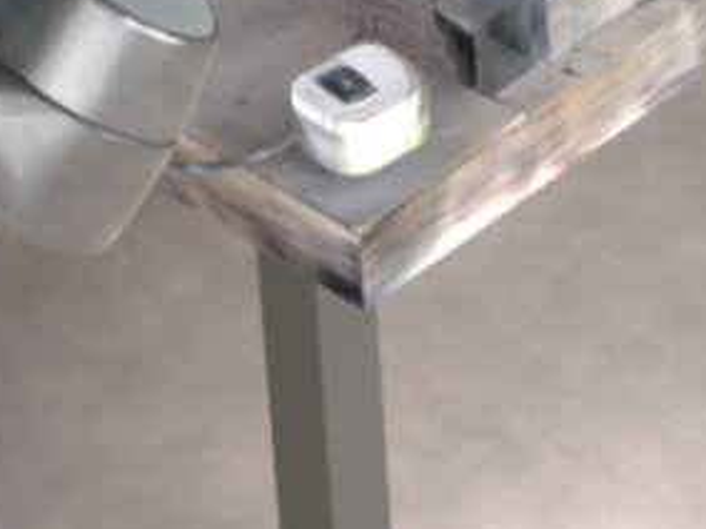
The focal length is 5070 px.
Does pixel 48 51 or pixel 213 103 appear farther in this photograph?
pixel 213 103

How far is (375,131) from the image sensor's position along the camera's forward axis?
2404 mm

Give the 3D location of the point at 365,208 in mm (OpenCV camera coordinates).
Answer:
(6, -27, 2402)

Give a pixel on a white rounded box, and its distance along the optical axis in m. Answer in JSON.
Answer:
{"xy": [380, 93], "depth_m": 2.411}

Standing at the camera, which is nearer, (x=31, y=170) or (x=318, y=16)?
(x=31, y=170)

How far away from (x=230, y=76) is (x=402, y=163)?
0.113 metres

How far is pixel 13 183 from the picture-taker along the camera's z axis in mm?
2036

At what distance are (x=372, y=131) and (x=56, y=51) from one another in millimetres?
402

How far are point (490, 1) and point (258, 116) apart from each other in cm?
12.6

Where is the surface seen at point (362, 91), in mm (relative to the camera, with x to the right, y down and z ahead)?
(5, -82, 2411)

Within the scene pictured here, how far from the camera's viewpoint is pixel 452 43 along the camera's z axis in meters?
2.462

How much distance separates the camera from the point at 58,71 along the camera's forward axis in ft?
6.637

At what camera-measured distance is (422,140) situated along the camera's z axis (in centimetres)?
243.3

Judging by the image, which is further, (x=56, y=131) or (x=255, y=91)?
(x=255, y=91)

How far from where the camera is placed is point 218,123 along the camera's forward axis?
2.459 metres

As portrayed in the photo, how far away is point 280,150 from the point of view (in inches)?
96.05

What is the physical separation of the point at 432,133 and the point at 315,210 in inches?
3.06

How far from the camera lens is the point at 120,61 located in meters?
2.021
